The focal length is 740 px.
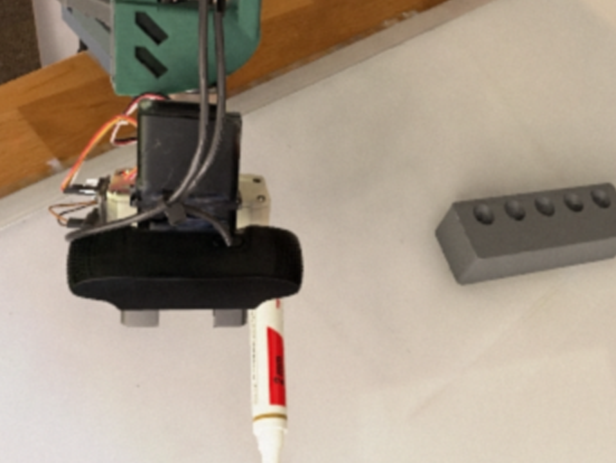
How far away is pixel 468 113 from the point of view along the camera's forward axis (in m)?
0.609

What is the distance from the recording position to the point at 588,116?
2.111 ft

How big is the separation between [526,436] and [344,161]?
0.762 feet

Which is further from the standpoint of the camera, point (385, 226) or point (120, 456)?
point (385, 226)

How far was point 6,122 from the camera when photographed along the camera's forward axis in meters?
0.508

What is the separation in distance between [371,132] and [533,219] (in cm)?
14.2

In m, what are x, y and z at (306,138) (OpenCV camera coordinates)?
(-0.001, -0.069, 0.552)

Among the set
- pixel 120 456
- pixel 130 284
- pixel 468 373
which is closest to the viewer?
pixel 130 284

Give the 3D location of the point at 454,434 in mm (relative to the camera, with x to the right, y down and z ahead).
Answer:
(89, 124, 441)

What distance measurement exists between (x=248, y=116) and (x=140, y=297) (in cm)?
27.5

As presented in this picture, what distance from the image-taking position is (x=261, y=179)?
383 millimetres

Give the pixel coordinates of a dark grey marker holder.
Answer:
(539, 234)

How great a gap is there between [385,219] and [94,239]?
0.875 feet

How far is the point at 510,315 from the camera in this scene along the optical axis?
1.646 feet

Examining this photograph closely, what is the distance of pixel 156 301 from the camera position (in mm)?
303

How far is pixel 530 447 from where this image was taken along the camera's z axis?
0.447 meters

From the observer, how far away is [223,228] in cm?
30.1

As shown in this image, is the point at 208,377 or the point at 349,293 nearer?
the point at 208,377

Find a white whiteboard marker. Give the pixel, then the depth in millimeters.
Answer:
[271,378], 349 millimeters
